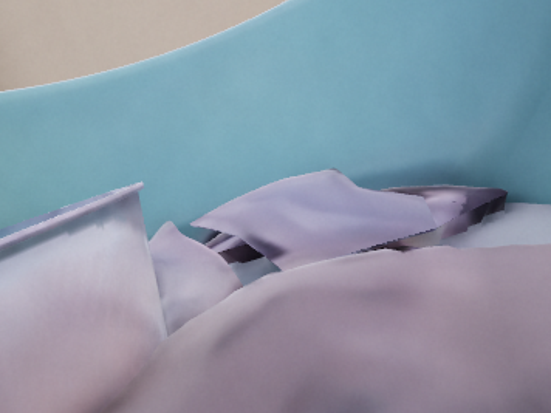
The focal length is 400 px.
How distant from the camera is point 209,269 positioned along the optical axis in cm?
16.7

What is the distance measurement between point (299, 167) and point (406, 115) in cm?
7.4

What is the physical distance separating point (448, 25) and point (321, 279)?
0.165 metres

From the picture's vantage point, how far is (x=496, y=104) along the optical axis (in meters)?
0.196

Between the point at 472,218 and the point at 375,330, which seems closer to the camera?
the point at 375,330

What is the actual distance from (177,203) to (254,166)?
59 millimetres

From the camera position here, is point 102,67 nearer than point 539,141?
No

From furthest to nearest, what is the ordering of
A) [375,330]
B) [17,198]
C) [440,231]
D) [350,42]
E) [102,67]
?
[102,67] → [350,42] → [17,198] → [440,231] → [375,330]

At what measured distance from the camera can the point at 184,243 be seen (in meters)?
0.196

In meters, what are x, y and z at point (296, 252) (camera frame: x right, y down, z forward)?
(0.006, 0.015, 0.131)

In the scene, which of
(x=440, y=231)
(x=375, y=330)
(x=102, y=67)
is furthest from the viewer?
(x=102, y=67)

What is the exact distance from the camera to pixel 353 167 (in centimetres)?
26.1

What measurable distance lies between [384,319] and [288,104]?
208 millimetres

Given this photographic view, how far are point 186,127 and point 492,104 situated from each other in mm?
179

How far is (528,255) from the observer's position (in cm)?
10.4

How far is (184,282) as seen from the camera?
16.2cm

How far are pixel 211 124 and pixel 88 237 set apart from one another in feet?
0.629

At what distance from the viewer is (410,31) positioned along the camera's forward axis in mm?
221

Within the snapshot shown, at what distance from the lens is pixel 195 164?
27.5cm

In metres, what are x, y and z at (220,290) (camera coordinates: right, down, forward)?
(-0.022, 0.032, 0.152)

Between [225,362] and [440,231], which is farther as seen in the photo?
[440,231]

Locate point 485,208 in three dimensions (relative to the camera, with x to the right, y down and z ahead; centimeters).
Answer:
(9.1, 0.1, 18.7)

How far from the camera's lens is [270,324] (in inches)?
3.39
